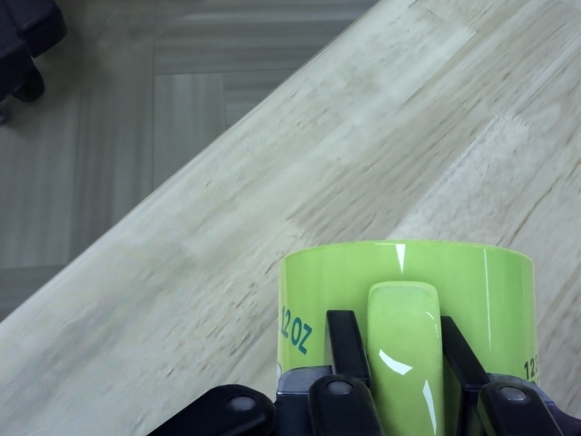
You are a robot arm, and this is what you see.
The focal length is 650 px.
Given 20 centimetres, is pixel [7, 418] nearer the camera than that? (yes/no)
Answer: no
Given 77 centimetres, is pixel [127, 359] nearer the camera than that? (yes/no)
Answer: yes
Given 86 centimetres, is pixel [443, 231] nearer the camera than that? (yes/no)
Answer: yes
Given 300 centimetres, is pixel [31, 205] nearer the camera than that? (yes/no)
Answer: yes
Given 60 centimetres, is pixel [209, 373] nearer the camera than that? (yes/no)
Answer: yes
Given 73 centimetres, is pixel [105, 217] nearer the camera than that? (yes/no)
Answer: no
